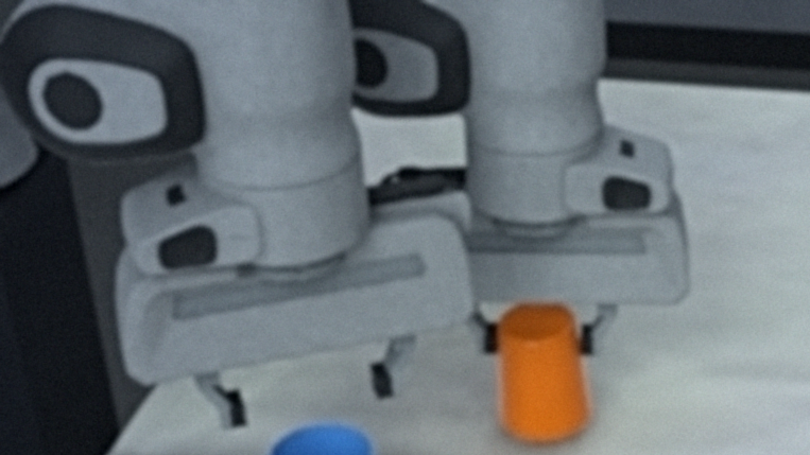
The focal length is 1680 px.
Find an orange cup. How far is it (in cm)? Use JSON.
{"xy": [549, 412], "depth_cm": 114.4}
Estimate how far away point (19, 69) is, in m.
0.836
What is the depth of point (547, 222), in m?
1.058
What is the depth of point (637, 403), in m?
1.211
